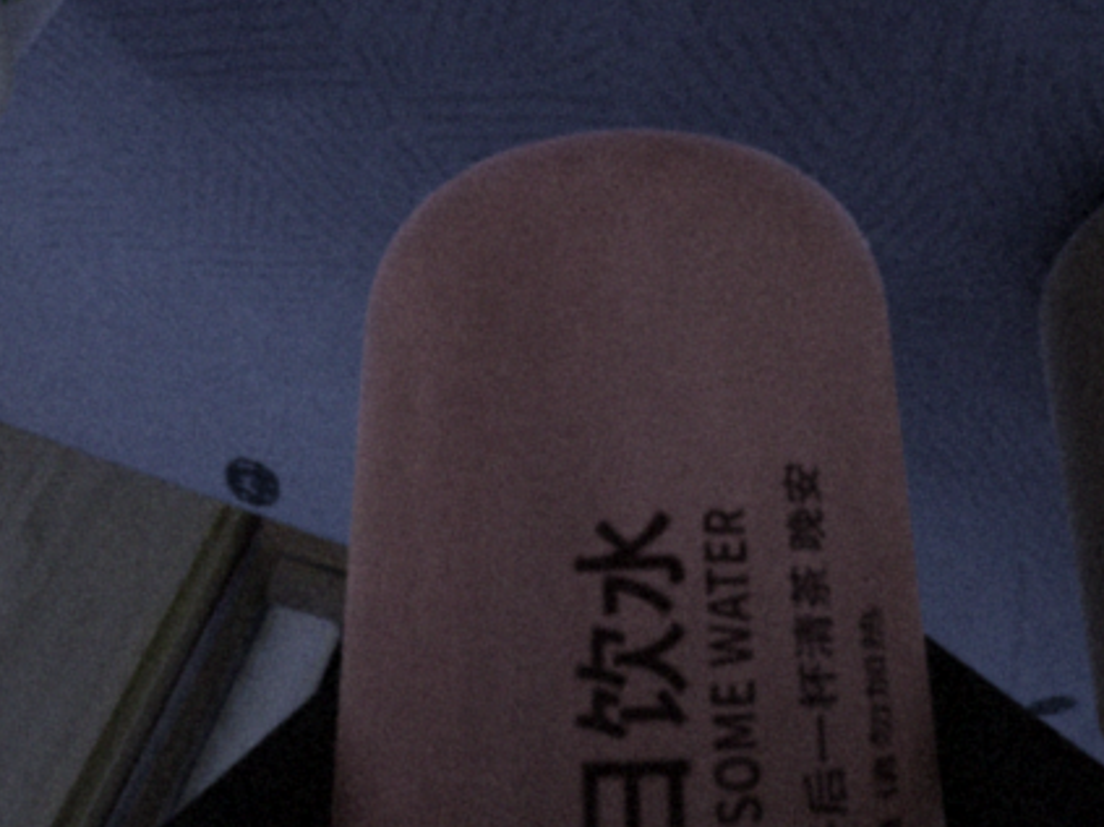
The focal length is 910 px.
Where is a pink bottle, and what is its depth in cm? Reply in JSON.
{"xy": [552, 630], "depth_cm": 7.1}
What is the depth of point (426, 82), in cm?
21.5
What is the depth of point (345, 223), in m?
0.257
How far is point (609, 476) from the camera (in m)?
0.074
